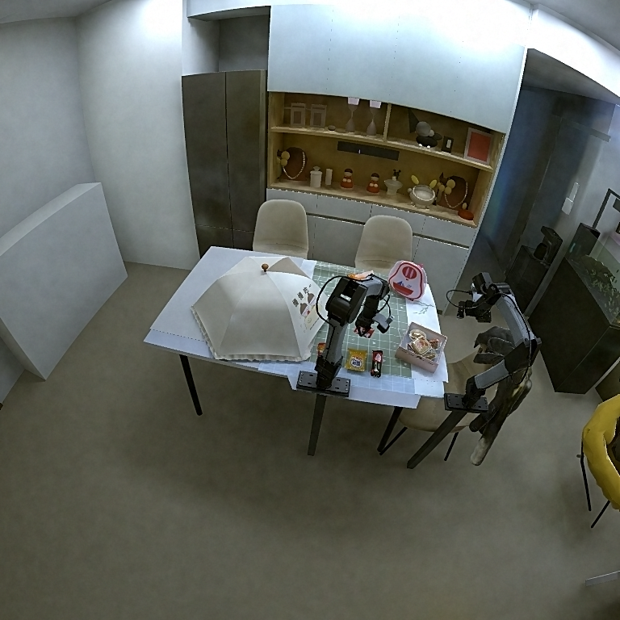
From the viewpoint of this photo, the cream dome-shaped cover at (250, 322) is 1.3 metres away.
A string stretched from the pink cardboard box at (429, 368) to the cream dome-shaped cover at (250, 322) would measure 0.8 metres.
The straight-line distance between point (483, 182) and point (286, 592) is 2.9 metres.
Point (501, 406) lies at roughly 1.2 metres from the camera.
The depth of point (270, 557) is 1.3 metres.
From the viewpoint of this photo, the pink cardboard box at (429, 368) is 1.3 metres away.
